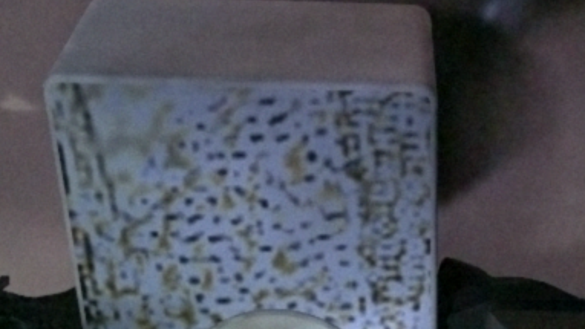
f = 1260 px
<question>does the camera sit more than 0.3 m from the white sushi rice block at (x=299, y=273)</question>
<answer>No.</answer>
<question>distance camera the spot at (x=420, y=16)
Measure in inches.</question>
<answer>5.1 in.</answer>
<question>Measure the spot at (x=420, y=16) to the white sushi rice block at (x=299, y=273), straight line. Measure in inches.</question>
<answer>1.2 in.</answer>
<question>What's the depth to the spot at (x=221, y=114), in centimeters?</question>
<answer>11.6 cm.</answer>
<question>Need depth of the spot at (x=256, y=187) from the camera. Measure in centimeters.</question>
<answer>11.9 cm.</answer>
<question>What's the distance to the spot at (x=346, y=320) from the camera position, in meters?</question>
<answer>0.126 m.</answer>
